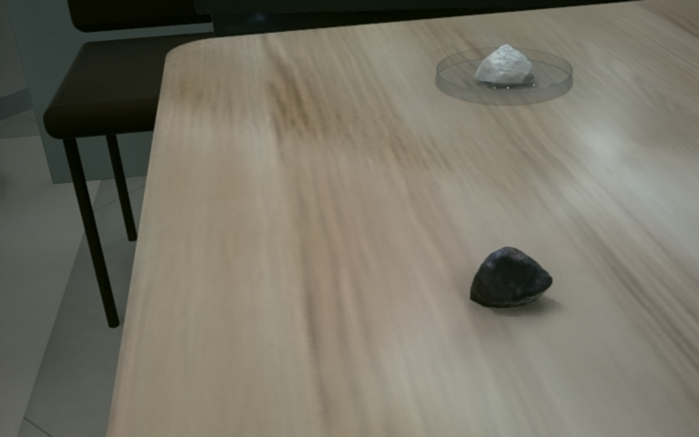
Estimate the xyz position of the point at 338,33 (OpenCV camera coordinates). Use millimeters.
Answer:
(-9, -154, 664)

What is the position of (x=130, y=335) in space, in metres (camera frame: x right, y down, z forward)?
(-0.088, 0.047, 0.322)

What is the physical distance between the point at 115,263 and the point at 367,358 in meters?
1.565

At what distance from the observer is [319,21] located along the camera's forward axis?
0.858 meters

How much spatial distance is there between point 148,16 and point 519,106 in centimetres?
124.8

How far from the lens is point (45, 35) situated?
76.20 inches

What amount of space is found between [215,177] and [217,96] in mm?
125

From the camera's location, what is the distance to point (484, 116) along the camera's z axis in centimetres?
49.8

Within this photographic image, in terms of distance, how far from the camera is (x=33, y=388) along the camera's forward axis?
142.8 centimetres

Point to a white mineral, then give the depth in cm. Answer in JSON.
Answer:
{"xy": [502, 67], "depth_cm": 53.5}

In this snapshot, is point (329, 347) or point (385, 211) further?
point (385, 211)

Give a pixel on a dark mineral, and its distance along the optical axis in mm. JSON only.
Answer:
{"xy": [490, 287], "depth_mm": 319}

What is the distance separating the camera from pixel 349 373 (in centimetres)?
29.6

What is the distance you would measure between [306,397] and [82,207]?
48.85 inches

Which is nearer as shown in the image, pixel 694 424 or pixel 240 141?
pixel 694 424

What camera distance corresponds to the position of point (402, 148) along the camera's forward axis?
0.463 meters

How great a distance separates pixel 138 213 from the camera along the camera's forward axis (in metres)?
1.971

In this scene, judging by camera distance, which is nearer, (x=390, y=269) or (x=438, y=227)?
(x=390, y=269)

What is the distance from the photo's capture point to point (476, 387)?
0.287 meters

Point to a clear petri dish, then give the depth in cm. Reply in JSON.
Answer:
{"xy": [449, 80], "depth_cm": 54.9}
